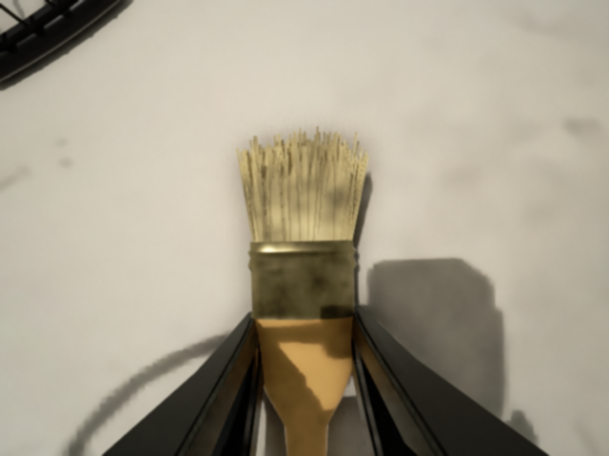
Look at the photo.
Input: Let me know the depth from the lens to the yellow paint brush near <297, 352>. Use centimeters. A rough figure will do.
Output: 8 centimeters
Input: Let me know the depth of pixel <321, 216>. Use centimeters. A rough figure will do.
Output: 8 centimeters
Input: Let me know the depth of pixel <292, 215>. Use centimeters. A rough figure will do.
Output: 8 centimeters
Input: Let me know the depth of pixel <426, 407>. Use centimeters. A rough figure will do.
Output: 4 centimeters
